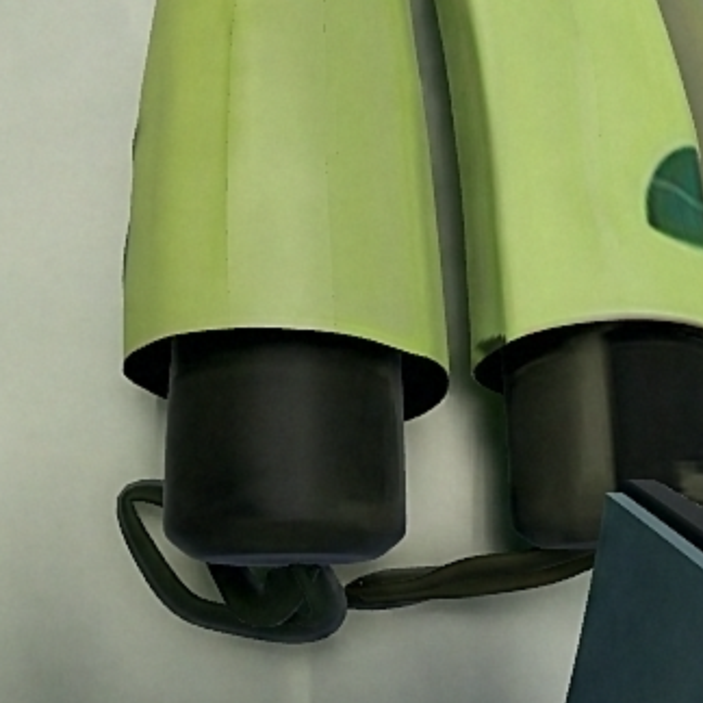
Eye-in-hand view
distance from the folded umbrella at (267, 452) to the surface at (339, 37) is roughly 7 cm
The estimated depth of the folded umbrella at (267, 452) from the camera is 9 cm.
The camera is separated from the surface at (192, 70) by 11 cm.
The actual distance between the surface at (291, 602) and the surface at (330, 309) is close to 5 cm.
A straight line from the surface at (628, 330) to the surface at (192, 70) would be 8 cm long.
The camera depth at the surface at (339, 37) is 11 cm.
